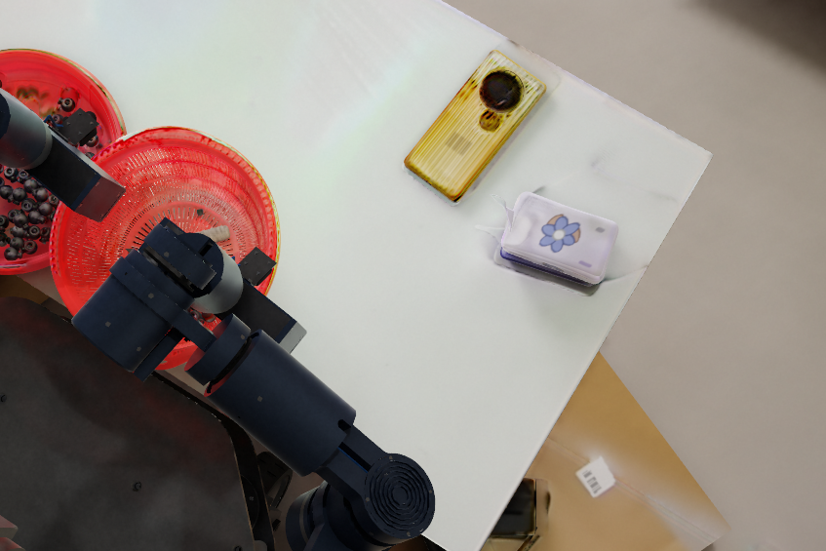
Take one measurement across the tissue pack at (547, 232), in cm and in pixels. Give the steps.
Real size: about 7.7 cm
Endpoints: (535, 269), (557, 202)
Size in the image = sqrt((557 - 535)^2 + (269 - 202)^2) = 71 px
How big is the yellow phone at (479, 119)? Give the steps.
Real size: about 16.4 cm
Endpoints: (428, 184), (521, 67)
Size in the image = sqrt((521 - 428)^2 + (184 - 67)^2) = 149 px
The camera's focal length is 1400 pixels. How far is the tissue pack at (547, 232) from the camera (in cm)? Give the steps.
Distance from the camera = focal length * real size / size in the image = 1400 * 7.7 / 71 = 151.8 cm
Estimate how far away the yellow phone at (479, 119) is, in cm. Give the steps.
Distance from the camera = focal length * real size / size in the image = 1400 * 16.4 / 149 = 154.1 cm
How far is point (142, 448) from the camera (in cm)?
162.5
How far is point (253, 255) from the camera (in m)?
1.358
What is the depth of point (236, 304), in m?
1.280
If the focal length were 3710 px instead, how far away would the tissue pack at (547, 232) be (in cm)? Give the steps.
Distance from the camera = focal length * real size / size in the image = 3710 * 7.7 / 71 = 402.4 cm
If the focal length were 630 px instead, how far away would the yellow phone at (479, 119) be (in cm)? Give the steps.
Distance from the camera = focal length * real size / size in the image = 630 * 16.4 / 149 = 69.3 cm
